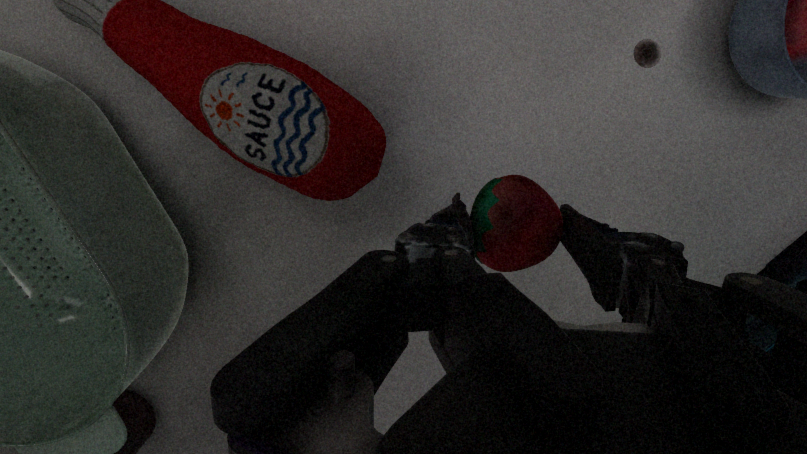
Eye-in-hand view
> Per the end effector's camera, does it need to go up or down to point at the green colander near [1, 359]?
down
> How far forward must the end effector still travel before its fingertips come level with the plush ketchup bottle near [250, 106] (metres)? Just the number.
0.025
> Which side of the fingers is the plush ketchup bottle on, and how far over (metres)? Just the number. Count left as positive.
0.145
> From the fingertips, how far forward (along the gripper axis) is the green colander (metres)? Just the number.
0.045
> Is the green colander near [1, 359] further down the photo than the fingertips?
yes
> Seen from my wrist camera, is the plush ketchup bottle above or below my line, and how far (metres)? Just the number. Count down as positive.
-0.054
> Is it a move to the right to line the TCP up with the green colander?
no
